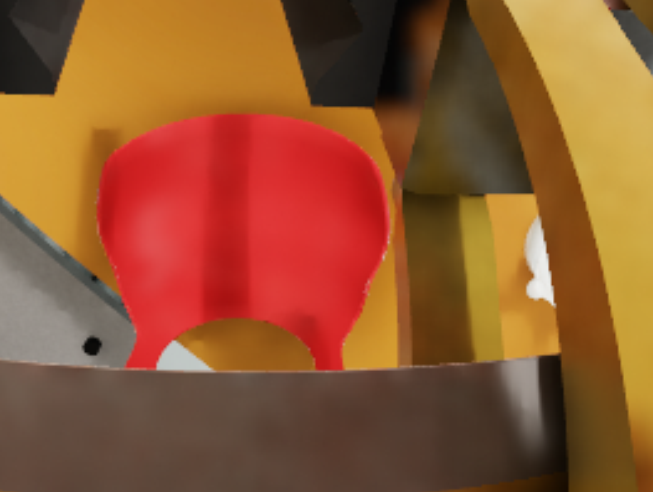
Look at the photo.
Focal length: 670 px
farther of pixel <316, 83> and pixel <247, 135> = pixel <247, 135>
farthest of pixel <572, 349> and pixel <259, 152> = pixel <259, 152>
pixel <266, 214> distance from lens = 10.0 inches
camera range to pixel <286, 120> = 9.0 inches
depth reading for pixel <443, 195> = 2.8 inches
